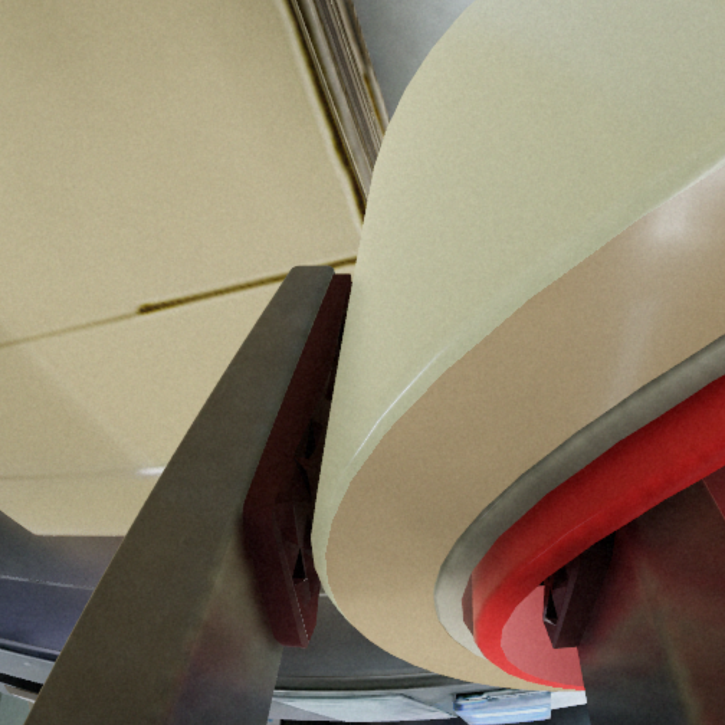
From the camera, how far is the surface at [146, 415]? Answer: That's 37.0 centimetres.
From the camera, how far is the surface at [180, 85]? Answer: That's 20.1 centimetres.
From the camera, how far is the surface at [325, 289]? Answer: That's 6.5 centimetres.
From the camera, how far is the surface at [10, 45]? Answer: That's 18.4 centimetres.
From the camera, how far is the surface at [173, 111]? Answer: That's 20.9 centimetres.
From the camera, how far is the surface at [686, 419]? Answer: That's 2.7 centimetres.
